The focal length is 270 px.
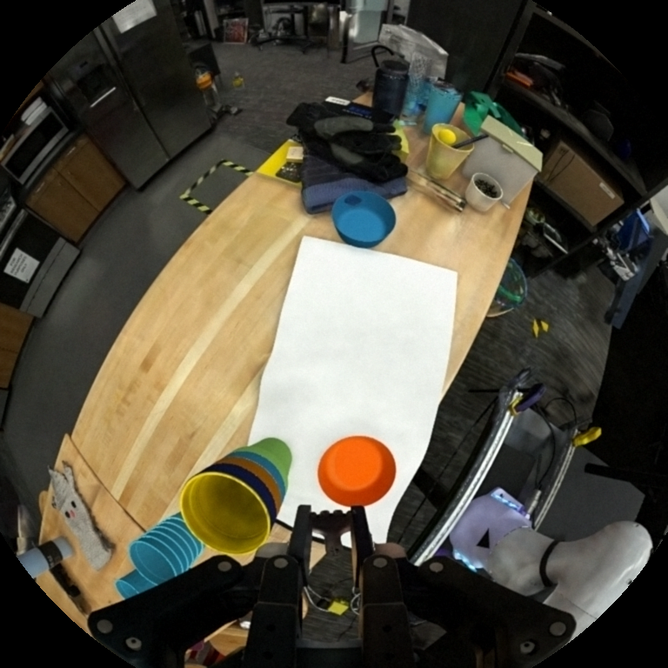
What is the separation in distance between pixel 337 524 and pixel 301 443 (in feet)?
0.99

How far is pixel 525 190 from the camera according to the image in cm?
55.1

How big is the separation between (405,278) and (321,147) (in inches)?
13.56

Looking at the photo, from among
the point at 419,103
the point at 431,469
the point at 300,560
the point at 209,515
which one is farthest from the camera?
the point at 431,469

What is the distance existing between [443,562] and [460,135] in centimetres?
70.3

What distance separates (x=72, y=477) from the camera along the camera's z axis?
0.36 metres

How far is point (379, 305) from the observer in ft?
1.51

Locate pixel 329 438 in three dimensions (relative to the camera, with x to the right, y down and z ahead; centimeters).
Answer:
(-0.8, 17.1, 41.3)

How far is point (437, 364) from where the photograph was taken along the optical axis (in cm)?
44.0

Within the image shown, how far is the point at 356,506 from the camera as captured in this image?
0.11 m

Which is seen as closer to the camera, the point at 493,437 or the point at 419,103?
the point at 493,437

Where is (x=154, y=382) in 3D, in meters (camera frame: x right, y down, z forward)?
(-0.343, 0.092, 0.426)

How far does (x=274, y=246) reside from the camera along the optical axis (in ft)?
1.59

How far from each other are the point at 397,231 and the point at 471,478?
0.52 meters

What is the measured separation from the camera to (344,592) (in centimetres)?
107.0

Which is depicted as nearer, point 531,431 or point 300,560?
point 300,560

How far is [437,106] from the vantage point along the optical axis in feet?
1.53
